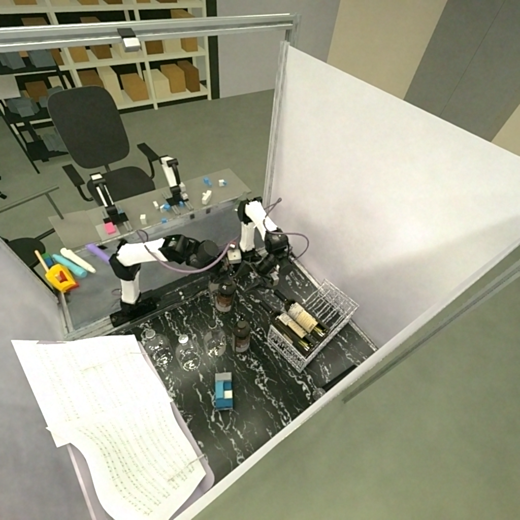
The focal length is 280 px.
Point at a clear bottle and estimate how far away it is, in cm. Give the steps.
Pixel: (187, 356)
Endpoints: (177, 360), (199, 351)
Span in the image = √((199 − 177)² + (360 − 351)²) = 24 px
Physical span ≈ 8.9 cm
Distance from the camera = focal length × physical span ÷ span in the image = 280 × 8.9 ÷ 24 = 103.8 cm
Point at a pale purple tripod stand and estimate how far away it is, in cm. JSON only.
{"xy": [204, 484], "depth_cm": 60.6}
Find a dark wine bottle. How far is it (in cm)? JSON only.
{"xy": [227, 293], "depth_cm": 109.0}
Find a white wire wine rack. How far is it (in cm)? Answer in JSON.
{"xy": [286, 343], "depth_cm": 113.9}
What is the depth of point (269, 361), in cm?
121.4
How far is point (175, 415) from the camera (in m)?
0.675
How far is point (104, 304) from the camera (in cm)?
132.2
